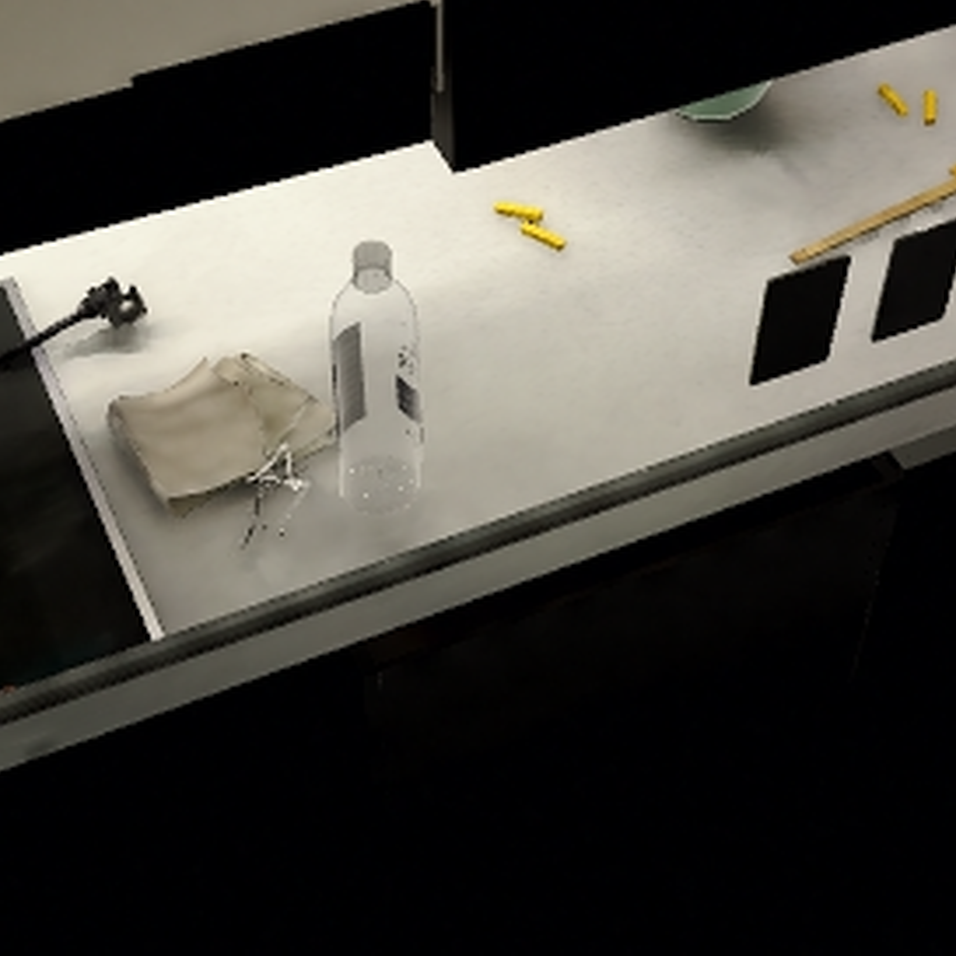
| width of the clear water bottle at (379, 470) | 7 cm |
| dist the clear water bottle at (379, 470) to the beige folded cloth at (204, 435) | 19 cm |
